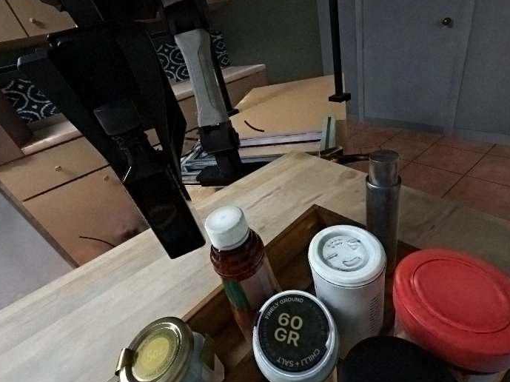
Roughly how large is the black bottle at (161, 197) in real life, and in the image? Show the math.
Physical size ≈ 12.7 cm
Endpoints: (120, 133), (195, 250)
Size in the image = √((195 - 120)² + (250 - 133)²) = 139 px
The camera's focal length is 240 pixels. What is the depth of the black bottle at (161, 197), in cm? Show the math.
Depth = focal length · physical size / size in the image = 240 · 12.7 / 139 = 21.9 cm
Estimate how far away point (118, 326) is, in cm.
28.9
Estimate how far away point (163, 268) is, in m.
0.352
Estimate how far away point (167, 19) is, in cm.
49.4
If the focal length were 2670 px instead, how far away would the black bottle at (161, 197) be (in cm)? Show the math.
Depth = focal length · physical size / size in the image = 2670 · 12.7 / 139 = 243.9 cm
